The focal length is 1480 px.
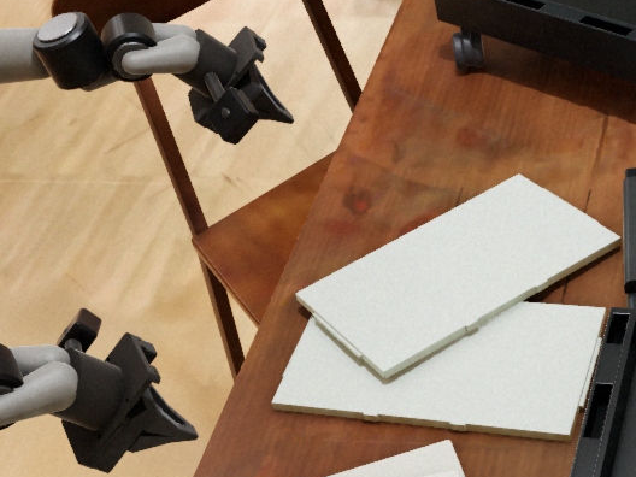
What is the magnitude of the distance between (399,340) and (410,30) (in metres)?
0.600

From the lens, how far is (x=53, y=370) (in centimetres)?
117.3

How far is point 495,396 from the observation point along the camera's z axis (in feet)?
4.411

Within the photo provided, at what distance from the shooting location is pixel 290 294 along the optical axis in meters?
1.533

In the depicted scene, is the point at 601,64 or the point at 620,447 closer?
the point at 620,447

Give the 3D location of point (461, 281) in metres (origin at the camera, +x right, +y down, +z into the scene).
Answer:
(0.142, 0.042, 1.462)

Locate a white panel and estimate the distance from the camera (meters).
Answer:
[394,333], 1.418 meters

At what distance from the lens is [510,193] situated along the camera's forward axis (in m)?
1.567

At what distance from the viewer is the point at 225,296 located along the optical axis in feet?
7.349

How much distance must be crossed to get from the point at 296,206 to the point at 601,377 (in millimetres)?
929

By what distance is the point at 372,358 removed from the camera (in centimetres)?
139.5

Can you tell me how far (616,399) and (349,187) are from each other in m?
0.499

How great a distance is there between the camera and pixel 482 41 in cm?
178.1

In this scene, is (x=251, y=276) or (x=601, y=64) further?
(x=251, y=276)

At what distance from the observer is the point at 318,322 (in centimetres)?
147.5

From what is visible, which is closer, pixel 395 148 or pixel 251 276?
pixel 395 148

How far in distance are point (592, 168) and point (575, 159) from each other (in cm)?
2.5

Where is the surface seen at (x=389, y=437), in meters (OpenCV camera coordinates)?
(0.065, 0.182, 1.347)
